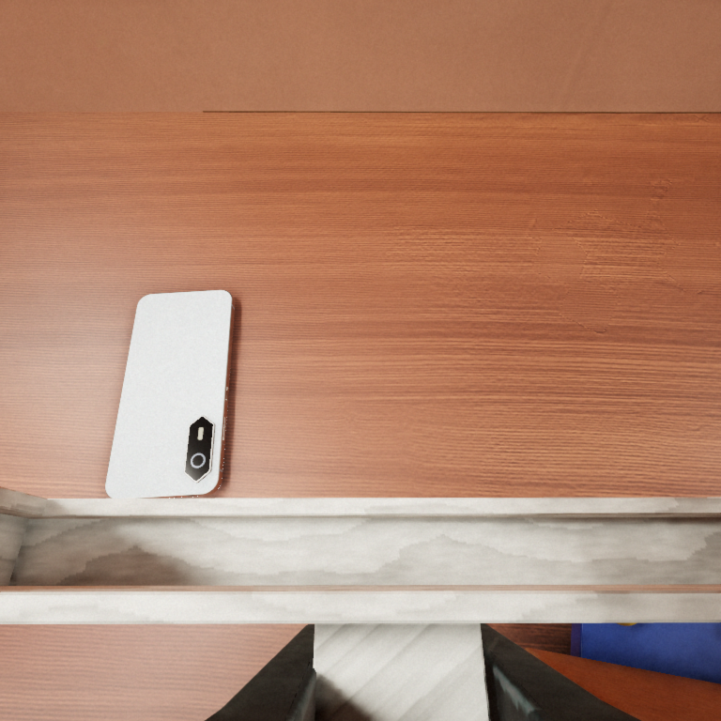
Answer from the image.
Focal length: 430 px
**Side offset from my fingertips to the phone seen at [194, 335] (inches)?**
4.8 left

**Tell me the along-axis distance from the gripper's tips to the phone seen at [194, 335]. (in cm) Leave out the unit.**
23.2

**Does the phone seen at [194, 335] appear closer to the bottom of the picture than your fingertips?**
no

